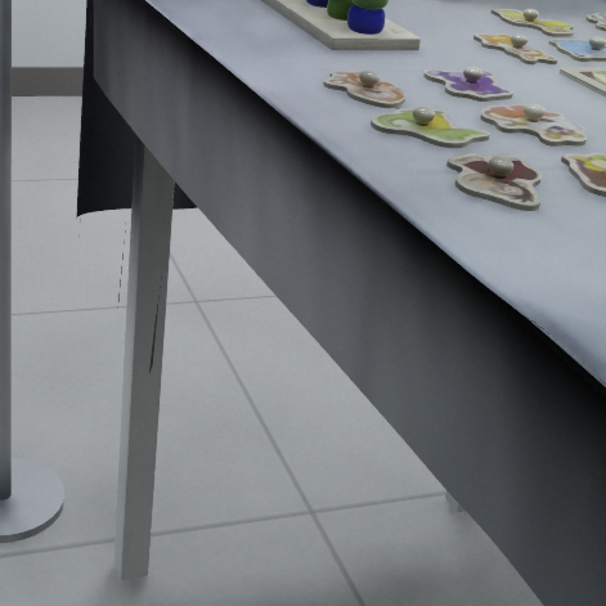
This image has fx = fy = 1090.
By my estimate, the wooden bead counting stand at column 330, row 35 is 0.79 m from the camera.
From the lens, the spot at pixel column 7, row 223 is about 1.25 m away.
In the real scene, the spot at pixel column 251, row 27 and the wooden bead counting stand at column 330, row 35 are separated by 0.07 m, point to point.
Of the spot at pixel column 573, row 508 and the spot at pixel column 551, row 77, the one with the larger depth is the spot at pixel column 551, row 77.
The z-distance from the camera to the spot at pixel column 192, row 143 is 0.82 m.
The distance between the lens and the spot at pixel column 251, row 27 is 0.83 m.
The spot at pixel column 586, row 348 appears at a camera distance of 0.43 m.
